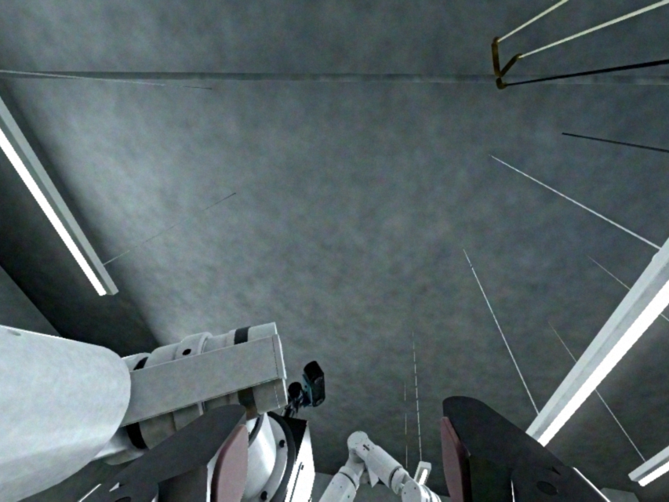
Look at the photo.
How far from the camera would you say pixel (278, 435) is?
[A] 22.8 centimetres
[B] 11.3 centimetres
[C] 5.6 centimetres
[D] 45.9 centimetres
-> D
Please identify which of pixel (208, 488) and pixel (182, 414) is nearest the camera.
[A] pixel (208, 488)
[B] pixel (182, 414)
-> A
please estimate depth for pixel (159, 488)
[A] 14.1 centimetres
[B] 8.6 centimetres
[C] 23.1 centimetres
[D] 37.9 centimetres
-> B
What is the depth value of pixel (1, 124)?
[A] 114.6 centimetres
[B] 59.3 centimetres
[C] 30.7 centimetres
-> A
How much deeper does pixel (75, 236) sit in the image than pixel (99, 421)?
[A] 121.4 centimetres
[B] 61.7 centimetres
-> A
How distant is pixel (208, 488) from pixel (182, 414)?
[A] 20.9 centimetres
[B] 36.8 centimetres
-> A
